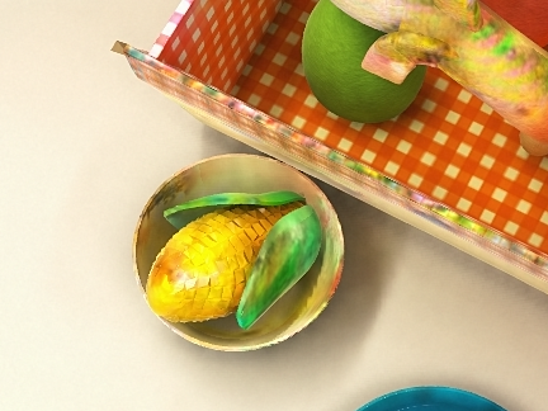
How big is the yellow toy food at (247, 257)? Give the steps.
Real size ≈ 6.2 cm
Endpoints: (162, 249), (312, 264)
Apparent size = sqrt((312 - 162)^2 + (264 - 249)^2) = 151 px
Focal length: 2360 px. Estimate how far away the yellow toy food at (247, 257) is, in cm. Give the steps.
Distance from the camera = focal length * real size / apparent size = 2360 * 6.2 / 151 = 96.9 cm
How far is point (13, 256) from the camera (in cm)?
96.4
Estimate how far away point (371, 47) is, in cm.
89.2
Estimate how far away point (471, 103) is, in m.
0.977
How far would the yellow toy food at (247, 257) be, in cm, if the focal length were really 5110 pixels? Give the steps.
Distance from the camera = focal length * real size / apparent size = 5110 * 6.2 / 151 = 209.8 cm
